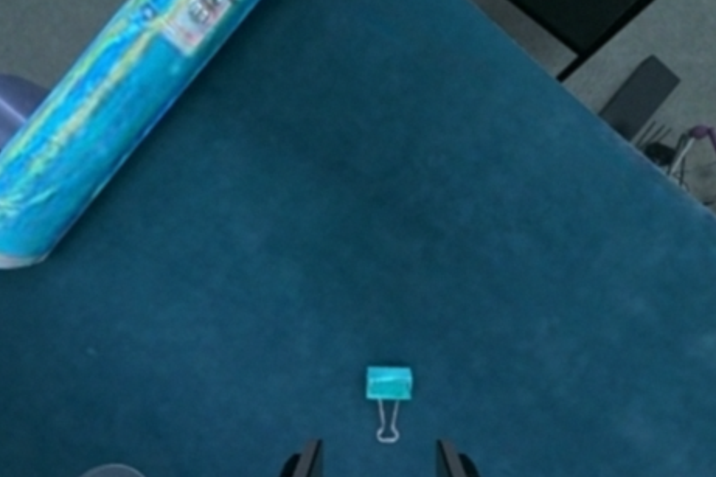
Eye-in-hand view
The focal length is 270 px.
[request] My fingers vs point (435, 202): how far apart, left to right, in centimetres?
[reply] 4 cm right to line up with point (435, 202).
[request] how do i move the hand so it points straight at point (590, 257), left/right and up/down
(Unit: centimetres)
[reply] Approximately 16 cm right and 9 cm up.
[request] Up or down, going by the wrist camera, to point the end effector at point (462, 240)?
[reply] Up from the camera's view.
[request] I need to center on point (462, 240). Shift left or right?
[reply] Right, judging by the image.
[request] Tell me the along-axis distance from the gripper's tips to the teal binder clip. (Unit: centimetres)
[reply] Approximately 7 cm.
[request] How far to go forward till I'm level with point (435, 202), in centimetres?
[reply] 8 cm more.
